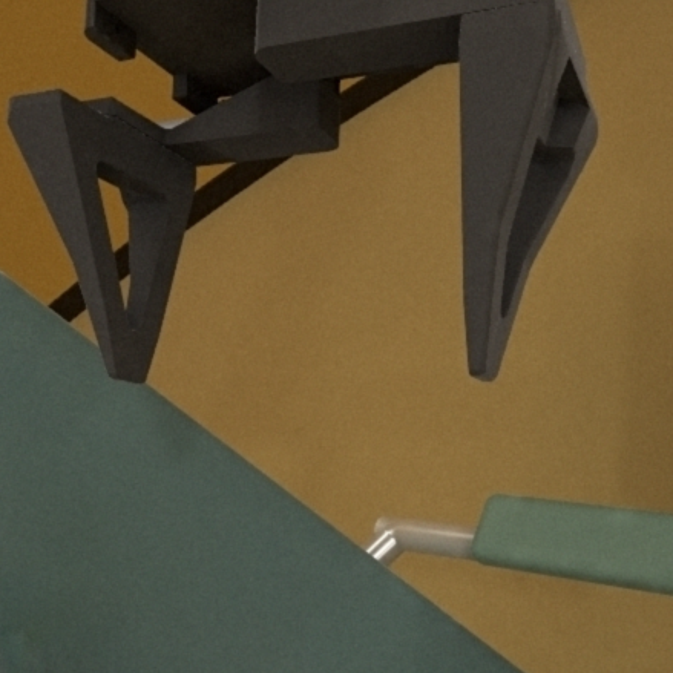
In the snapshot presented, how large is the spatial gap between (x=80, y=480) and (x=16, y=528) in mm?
40

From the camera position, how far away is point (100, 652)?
1.611ft

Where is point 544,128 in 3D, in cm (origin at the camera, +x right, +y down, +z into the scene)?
(5.1, -5.1, 23.5)

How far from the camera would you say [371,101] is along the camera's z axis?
210.3 centimetres

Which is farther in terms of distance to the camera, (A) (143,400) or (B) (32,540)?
(A) (143,400)

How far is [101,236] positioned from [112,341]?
28 millimetres

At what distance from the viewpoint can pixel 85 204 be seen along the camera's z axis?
0.25 metres

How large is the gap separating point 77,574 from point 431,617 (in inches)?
10.00

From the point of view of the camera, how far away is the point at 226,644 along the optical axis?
0.54m

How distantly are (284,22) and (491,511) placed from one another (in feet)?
1.40

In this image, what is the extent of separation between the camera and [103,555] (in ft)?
1.63

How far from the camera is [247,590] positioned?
1.797 ft

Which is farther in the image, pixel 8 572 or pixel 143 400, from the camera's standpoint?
pixel 143 400

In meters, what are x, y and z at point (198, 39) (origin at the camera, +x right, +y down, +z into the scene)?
(-0.039, -0.083, 0.269)

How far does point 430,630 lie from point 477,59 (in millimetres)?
497

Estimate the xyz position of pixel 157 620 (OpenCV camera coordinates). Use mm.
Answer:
(-100, 158, 514)

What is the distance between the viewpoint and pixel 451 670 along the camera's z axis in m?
0.64

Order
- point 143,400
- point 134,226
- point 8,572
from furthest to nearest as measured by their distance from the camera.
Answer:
point 143,400 → point 8,572 → point 134,226

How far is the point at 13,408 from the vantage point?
18.61 inches

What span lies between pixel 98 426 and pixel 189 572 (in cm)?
10.0

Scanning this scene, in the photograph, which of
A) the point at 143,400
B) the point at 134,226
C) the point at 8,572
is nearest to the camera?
the point at 134,226

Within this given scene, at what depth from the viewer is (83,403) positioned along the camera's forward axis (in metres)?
0.49
